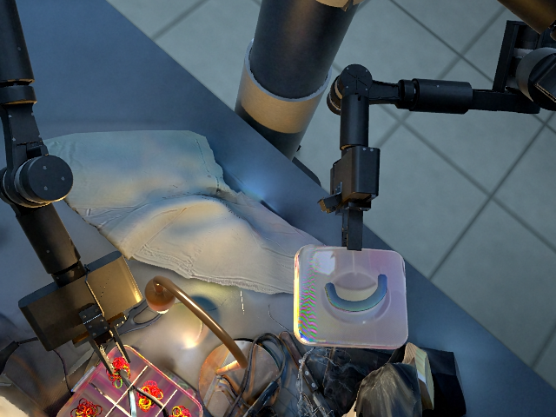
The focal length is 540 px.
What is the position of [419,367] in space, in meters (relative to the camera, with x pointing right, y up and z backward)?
(0.228, -0.256, -0.866)

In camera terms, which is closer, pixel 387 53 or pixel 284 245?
pixel 284 245

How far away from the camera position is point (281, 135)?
118.3cm

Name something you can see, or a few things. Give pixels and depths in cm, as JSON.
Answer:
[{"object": "light grey cloth", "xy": [124, 195], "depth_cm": 100.3}, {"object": "black handled scissors", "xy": [121, 331], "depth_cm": 93.2}, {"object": "dark handled knife", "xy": [314, 387], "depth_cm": 95.0}, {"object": "copper desk lamp", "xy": [215, 391], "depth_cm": 93.0}]

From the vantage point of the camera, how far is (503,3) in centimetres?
63.4

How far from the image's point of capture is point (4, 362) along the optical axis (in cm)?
81.6

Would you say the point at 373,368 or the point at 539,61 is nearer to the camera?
the point at 539,61

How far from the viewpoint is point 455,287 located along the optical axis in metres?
1.892

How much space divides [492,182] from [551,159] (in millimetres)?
302

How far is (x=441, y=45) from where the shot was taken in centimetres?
226.1

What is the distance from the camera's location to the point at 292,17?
85.0 centimetres

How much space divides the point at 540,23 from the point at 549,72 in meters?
0.059

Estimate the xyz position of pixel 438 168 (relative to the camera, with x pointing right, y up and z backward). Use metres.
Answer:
(0.613, 0.151, -2.048)

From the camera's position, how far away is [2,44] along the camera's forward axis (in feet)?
2.051

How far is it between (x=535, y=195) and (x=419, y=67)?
0.686 metres

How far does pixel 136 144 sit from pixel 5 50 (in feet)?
1.392

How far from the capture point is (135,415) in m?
0.806

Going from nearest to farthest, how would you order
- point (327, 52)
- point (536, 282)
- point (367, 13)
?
1. point (327, 52)
2. point (536, 282)
3. point (367, 13)
